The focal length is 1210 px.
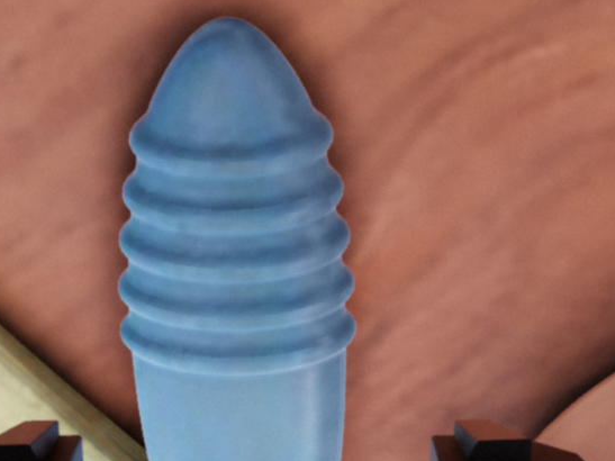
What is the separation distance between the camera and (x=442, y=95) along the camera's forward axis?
0.412ft

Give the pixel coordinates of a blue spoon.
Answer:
(220, 136)

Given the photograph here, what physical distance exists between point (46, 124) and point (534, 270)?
5.7cm

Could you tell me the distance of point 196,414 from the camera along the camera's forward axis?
12.6 centimetres

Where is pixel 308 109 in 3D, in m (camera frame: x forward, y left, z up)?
(0.118, 0.000, 0.012)

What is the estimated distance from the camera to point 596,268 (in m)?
0.139

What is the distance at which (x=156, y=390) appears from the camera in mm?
127

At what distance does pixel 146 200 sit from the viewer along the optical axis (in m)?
0.118

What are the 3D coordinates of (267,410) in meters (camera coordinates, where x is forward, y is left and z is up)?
(0.126, 0.004, -0.019)

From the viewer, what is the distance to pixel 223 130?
115 mm

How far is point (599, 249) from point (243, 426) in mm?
45

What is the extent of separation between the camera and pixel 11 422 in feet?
0.453

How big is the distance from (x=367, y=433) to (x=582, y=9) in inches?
2.35

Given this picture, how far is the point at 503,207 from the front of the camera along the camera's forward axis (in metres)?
0.133
